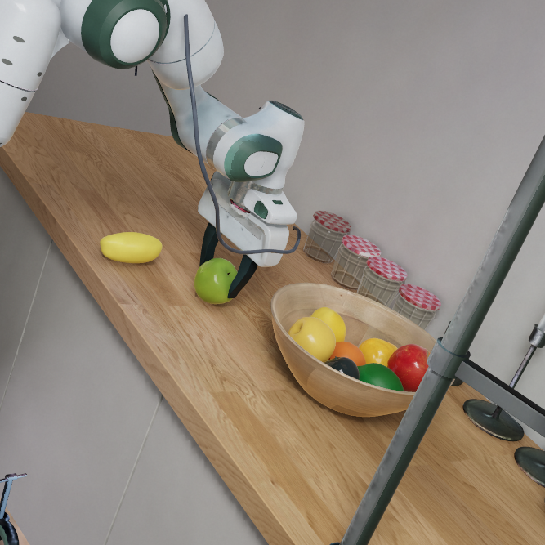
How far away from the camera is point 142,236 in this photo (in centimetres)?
165.6

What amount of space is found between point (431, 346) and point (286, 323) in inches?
10.06

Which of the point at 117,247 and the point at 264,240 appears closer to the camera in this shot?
the point at 264,240

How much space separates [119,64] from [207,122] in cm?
36.2

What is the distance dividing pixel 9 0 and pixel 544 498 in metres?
1.078

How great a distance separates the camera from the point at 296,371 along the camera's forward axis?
1.422 m

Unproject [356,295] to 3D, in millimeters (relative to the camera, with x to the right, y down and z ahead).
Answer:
(150, 41, 1627)

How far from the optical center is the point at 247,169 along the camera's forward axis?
1.442 m

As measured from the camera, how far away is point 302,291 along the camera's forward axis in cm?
157.4

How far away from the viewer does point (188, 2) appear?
118.4 cm

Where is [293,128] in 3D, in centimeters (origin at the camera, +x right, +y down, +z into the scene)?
(3.5, -23.5, 148.9)

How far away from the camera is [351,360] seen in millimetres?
1434

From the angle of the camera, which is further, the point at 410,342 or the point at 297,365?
the point at 410,342

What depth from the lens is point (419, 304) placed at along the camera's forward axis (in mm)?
1768

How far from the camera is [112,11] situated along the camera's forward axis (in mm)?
1057

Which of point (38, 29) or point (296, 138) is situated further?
point (296, 138)

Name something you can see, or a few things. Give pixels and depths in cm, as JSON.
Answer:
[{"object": "green apple", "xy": [213, 278], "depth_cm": 160.4}]

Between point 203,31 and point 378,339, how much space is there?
602 mm
